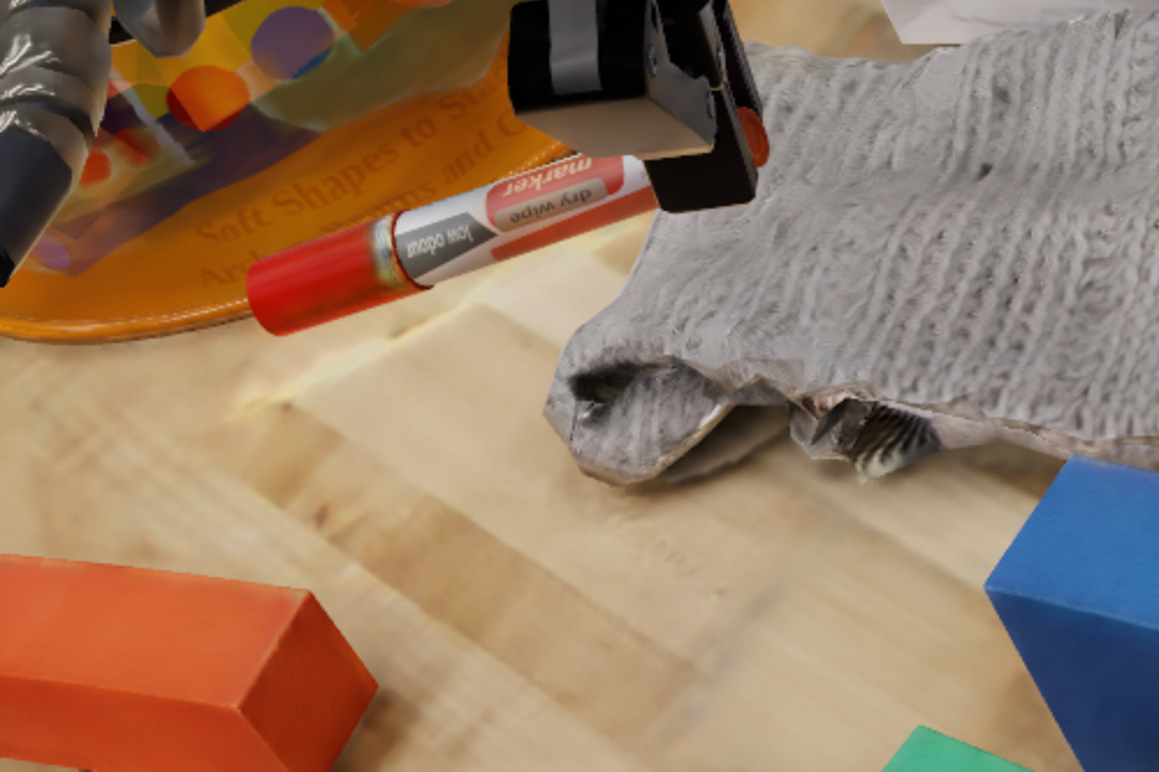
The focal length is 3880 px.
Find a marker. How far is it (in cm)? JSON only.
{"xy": [550, 198], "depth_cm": 83.5}
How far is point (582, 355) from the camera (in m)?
0.941
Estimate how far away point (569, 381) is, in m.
0.944
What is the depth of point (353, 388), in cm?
102.6
